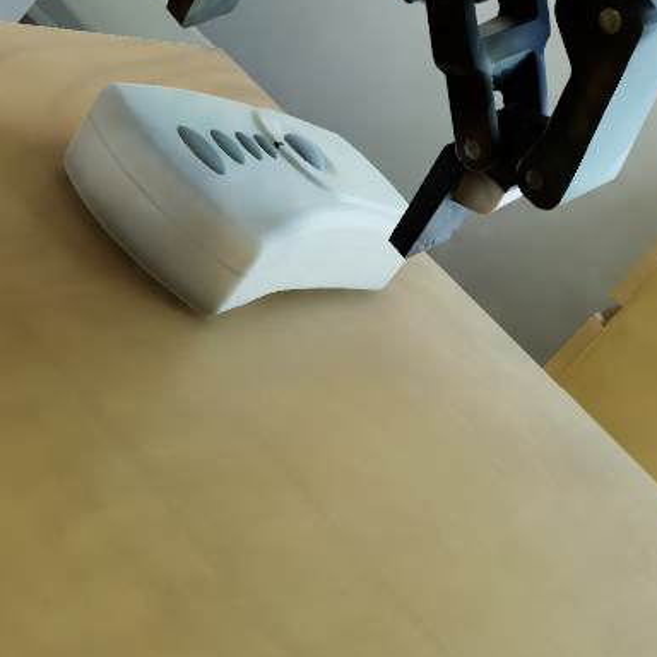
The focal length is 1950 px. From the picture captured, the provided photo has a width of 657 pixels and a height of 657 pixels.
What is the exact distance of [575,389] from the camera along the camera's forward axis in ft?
6.268

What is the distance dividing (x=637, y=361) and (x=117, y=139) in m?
1.448

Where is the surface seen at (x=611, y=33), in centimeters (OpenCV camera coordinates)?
(6.4, -6.6, 43.7)

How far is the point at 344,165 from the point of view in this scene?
21.82 inches

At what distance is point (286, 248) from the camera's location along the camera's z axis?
0.500 meters

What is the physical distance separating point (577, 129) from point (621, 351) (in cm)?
145.9

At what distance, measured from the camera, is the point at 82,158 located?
1.622 feet

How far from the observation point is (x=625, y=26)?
43.4 cm

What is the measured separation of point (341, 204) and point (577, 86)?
3.85 inches

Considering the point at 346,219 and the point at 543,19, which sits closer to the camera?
the point at 543,19

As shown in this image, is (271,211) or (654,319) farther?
(654,319)

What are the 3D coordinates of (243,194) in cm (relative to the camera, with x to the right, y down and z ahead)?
(-2.1, -3.4, 48.7)

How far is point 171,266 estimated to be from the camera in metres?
0.483

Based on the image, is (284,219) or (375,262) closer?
(284,219)

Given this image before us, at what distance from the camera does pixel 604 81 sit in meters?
0.442

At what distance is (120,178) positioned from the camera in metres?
0.483

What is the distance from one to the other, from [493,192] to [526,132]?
0.059 ft
